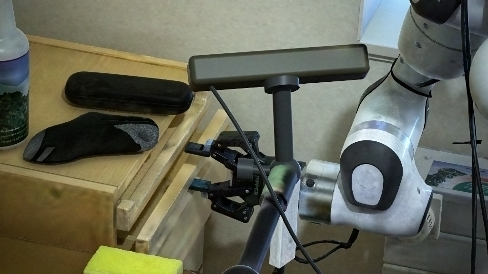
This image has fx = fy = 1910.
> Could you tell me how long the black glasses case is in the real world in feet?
0.6 feet, roughly.
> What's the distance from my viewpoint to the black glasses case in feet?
I'd estimate 9.0 feet.
